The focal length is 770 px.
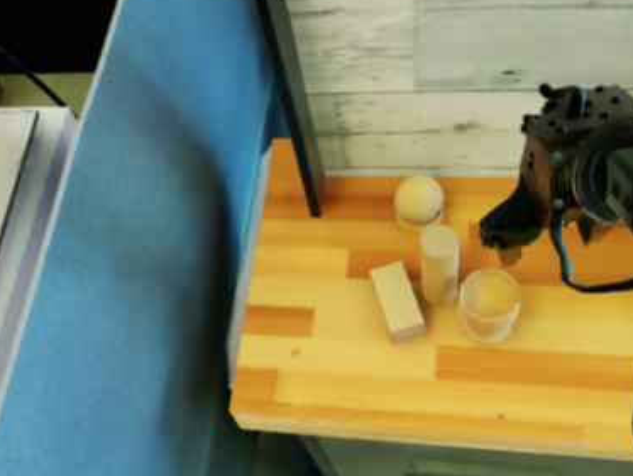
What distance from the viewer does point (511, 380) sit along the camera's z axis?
62.2 cm

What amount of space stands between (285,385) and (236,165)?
1.097ft

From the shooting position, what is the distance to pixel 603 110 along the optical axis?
36.1 cm

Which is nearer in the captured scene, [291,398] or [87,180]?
[87,180]

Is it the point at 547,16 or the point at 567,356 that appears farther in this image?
the point at 567,356

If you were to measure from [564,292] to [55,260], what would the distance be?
0.413m

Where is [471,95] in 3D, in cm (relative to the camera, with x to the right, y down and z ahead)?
(12.3, -11.3, 62.7)

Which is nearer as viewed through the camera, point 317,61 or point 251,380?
point 317,61

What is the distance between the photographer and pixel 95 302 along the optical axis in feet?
1.888

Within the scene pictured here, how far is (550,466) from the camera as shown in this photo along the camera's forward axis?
0.716 m

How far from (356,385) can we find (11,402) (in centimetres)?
28.0

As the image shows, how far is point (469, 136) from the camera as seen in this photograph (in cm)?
67.3

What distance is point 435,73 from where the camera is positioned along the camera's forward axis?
2.000 ft

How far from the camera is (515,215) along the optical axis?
510 millimetres

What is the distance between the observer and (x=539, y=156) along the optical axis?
0.367 m

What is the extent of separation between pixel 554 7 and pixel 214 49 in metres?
0.384

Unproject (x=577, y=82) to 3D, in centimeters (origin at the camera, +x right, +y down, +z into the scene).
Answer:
(19.8, -11.7, 60.0)
